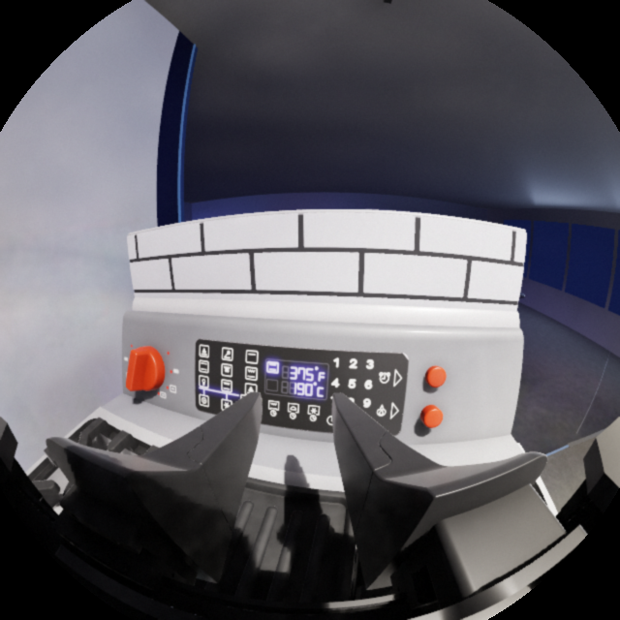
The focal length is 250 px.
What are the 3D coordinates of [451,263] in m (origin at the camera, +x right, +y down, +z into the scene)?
(0.098, -0.032, 0.149)

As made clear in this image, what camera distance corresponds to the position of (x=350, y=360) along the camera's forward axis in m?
0.16

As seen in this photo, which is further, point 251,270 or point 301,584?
point 251,270

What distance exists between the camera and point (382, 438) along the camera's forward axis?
0.06 meters

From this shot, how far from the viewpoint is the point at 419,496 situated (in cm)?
2.7

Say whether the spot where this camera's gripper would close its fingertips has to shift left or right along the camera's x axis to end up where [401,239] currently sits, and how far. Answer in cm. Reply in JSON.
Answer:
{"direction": "right", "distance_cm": 6.6}

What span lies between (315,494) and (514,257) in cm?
20.7

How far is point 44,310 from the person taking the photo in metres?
0.39

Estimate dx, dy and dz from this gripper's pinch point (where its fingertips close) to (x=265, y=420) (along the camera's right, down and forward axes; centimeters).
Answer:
(-2.7, 4.2, 6.8)

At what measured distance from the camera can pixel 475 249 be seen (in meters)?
0.14

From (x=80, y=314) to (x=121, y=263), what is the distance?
0.814 feet

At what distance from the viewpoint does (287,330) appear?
16.9 centimetres

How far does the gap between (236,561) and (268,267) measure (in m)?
0.18

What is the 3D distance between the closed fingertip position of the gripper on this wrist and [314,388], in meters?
0.07

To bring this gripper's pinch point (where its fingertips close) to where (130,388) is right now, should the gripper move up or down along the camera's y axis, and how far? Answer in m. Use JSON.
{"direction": "down", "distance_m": 0.027}

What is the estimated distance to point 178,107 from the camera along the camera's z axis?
0.79m

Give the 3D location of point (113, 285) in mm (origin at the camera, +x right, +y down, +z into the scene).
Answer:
(-685, -86, 667)

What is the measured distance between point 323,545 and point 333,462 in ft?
0.20

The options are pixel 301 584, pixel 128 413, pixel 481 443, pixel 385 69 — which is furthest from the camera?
pixel 385 69

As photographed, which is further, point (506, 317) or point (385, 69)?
point (385, 69)

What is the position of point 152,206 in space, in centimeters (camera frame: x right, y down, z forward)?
(-65.5, -42.9, 81.7)

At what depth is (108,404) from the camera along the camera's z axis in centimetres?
16.9

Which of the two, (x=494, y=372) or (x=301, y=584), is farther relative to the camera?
(x=494, y=372)

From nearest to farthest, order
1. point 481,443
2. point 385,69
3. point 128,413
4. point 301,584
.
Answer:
point 301,584
point 481,443
point 128,413
point 385,69

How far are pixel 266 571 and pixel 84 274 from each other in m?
0.86

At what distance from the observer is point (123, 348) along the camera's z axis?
0.20 m

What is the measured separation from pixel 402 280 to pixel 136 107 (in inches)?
44.96
